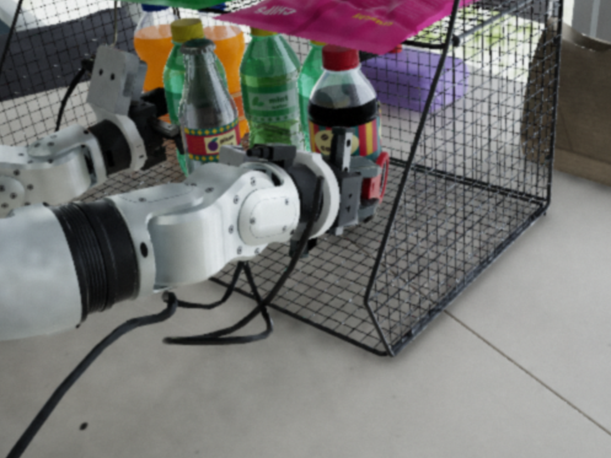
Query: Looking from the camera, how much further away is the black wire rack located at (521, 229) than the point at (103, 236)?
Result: 11.5 inches
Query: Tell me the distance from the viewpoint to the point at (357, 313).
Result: 24.7 inches
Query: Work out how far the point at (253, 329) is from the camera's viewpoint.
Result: 24.3 inches
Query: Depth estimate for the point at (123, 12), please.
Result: 91.2 inches
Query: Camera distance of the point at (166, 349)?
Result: 23.8 inches
